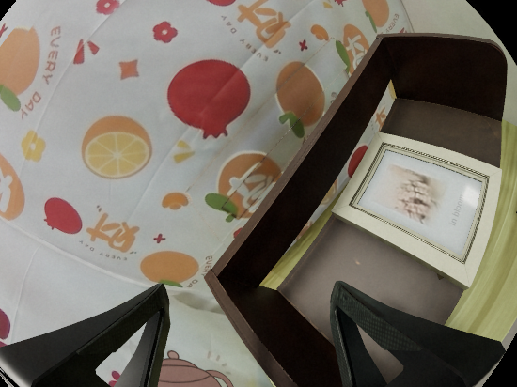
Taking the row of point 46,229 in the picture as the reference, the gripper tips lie below it.
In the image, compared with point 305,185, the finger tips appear lower.
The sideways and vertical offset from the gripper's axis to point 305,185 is 5.6 cm right and 2.0 cm up.
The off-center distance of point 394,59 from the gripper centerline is 22.4 cm right.
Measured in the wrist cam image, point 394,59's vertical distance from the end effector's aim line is 20.4 cm up.
